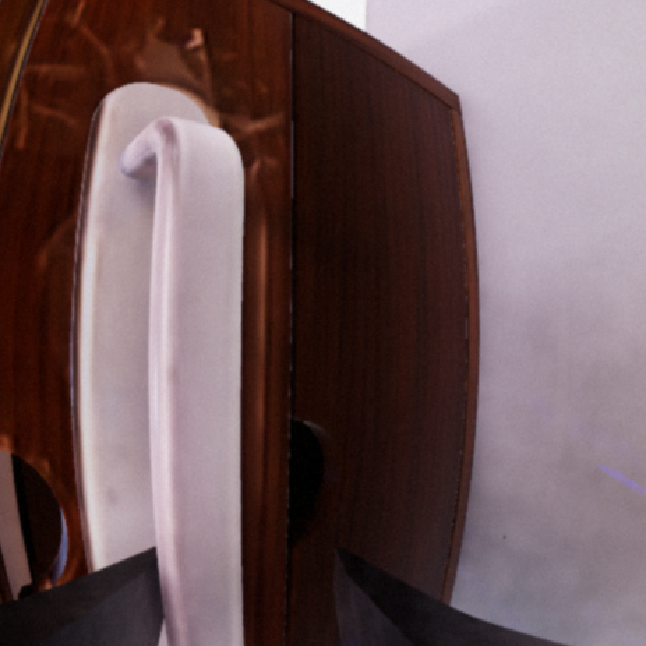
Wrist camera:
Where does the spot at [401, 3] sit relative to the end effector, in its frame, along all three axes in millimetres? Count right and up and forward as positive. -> (91, 270, 135)
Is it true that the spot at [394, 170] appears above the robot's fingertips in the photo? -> yes
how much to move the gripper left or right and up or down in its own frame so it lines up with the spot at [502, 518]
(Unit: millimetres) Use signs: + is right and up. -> (116, -44)
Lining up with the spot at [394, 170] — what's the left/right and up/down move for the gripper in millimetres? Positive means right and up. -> (51, 112)
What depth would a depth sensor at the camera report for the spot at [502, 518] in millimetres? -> 163
